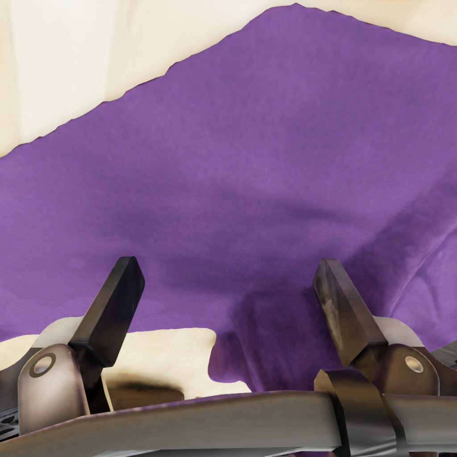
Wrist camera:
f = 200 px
(1) Is the arm lined up on the spot at (365, 129), give or take 3.3 cm? True or false?
Solution: False.
(2) what depth is the spot at (365, 129) at
Measure in cm.
Solution: 7.6 cm.
(3) Along the approach direction, how far is the spot at (200, 20) past the fingertips? Measure in cm.
Solution: 0.8 cm.
(4) How close are the fingertips to the spot at (132, 27), distance-wise? Measure in cm.
Solution: 9.2 cm.
(5) How far do I need to slide sideways to line up with the spot at (200, 20)? Measure in cm.
Solution: 0.9 cm left.
